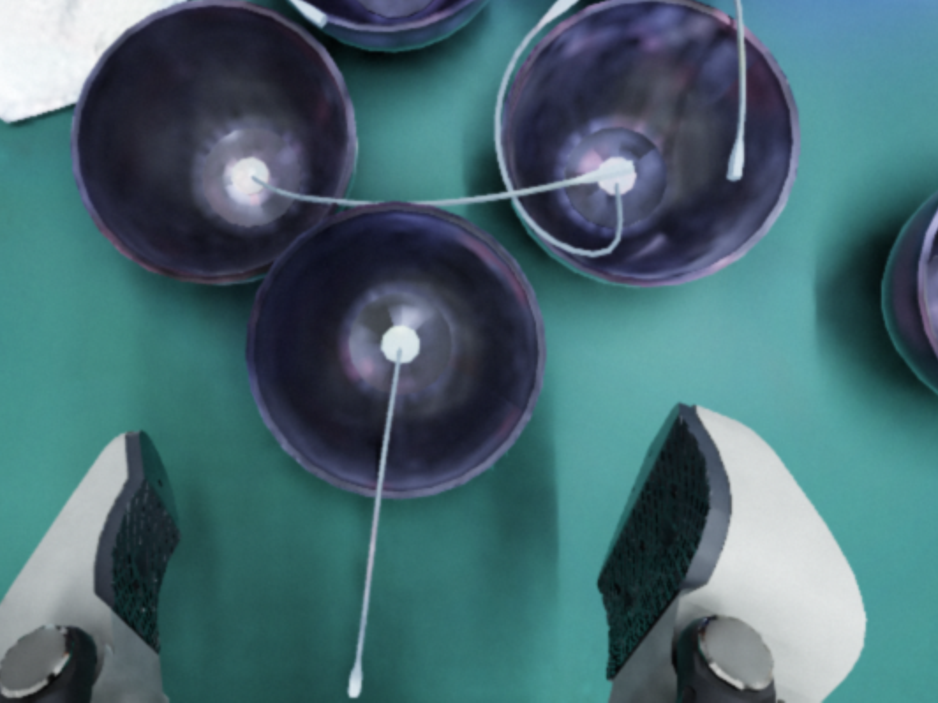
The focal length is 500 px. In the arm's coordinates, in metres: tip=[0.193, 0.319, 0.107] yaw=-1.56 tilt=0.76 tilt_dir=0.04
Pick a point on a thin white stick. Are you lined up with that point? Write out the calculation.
Thin white stick: at (734, 161)
Where the gripper would land, going straight down: (416, 398)
Gap right in the picture ≈ 0.083 m
Gap up in the picture ≈ 0.062 m
Picture right, in the arm's axes = (cos(yaw), sin(yaw)) = (cos(-1.56), sin(-1.56)) = (0.011, -1.000)
Picture up, in the arm's axes = (-sin(yaw), cos(yaw)) = (1.000, 0.011)
Move = gap right · picture right + gap up · picture up = 0.083 · (0.011, -1.000) + 0.062 · (1.000, 0.011) = (0.063, -0.082) m
Target = tip + move = (0.193, 0.319) + (0.063, -0.082) = (0.256, 0.237) m
Distance to move = √(0.063² + (-0.082)²) = 0.103 m
Lined up (within 0.02 m)? 0.103 ≥ 0.02, so no
